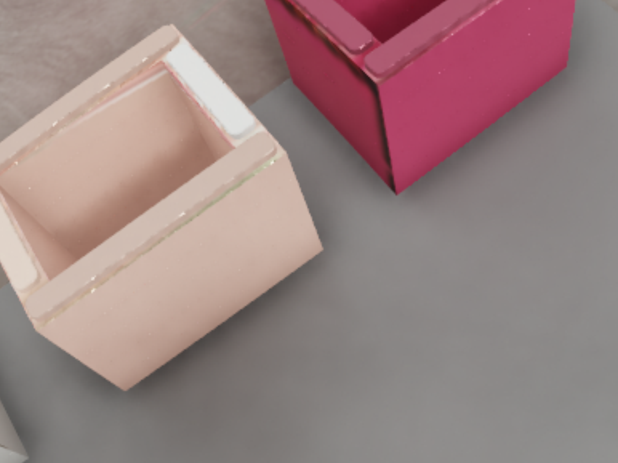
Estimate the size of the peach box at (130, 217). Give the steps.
Physical size ≈ 6.2 cm
Endpoints: (19, 298), (262, 123)
Size in the image = √((262 − 19)² + (298 − 123)²) = 299 px
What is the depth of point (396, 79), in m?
0.155
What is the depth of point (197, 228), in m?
0.157
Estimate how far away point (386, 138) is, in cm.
17.2
